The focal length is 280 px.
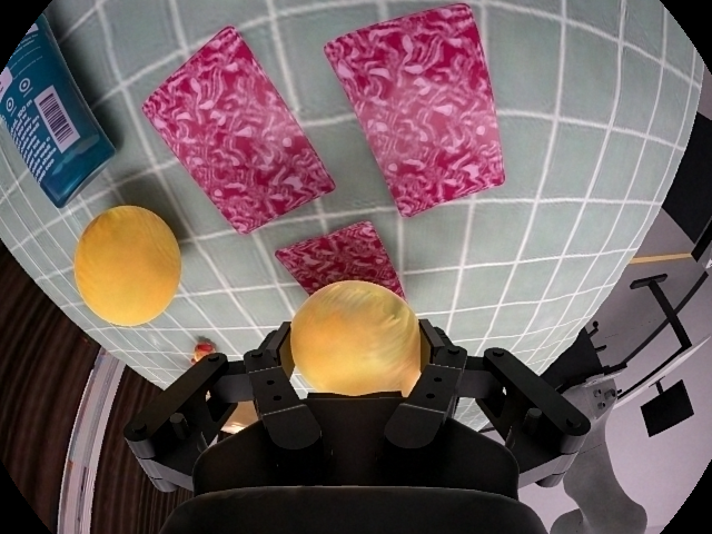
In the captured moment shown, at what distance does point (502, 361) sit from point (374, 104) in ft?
0.365

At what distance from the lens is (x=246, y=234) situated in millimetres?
138

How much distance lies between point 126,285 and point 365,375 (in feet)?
0.372

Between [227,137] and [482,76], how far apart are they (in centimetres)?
10.8

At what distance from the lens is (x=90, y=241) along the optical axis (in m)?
0.083

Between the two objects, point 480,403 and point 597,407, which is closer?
point 480,403

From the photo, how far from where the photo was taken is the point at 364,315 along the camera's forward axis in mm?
120

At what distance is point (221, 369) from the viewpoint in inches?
3.80

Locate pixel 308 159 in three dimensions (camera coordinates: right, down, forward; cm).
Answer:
(-2.0, -4.6, 11.3)

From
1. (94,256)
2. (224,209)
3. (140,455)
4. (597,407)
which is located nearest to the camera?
(140,455)

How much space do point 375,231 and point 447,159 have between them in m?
0.051

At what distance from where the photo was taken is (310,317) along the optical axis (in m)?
0.126

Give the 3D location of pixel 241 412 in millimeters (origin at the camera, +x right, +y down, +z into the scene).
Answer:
(-135, 172, 280)

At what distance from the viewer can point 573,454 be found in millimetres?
49

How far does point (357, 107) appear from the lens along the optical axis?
9.6cm

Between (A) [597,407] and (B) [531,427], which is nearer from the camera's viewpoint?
(B) [531,427]

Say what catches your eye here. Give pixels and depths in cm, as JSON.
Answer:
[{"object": "blue spray bottle", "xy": [69, 141], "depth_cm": 6.3}, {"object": "yellow ball", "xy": [109, 267], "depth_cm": 8.6}, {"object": "playing card", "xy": [445, 120], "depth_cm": 9.9}]

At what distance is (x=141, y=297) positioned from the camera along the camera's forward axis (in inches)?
3.90
